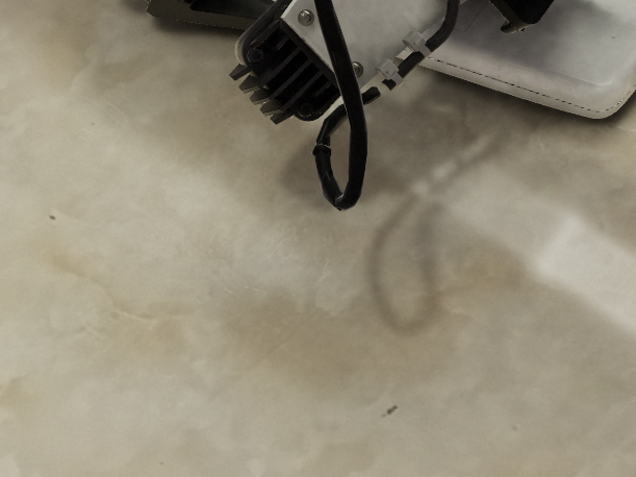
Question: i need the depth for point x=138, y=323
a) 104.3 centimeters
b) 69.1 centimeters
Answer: b

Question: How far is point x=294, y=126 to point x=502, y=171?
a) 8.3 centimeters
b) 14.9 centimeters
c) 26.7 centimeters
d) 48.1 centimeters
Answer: a

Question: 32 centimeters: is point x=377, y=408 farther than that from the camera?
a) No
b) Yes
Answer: b

